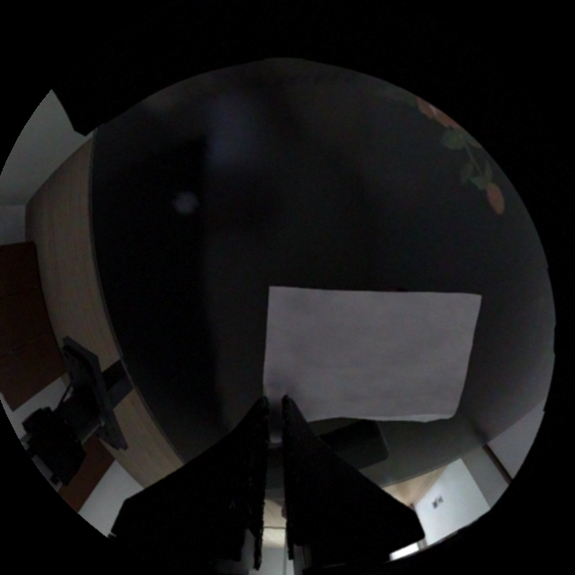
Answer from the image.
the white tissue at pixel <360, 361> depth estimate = 89 millimeters
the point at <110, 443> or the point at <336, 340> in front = the point at <336, 340>
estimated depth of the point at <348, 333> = 88 millimeters
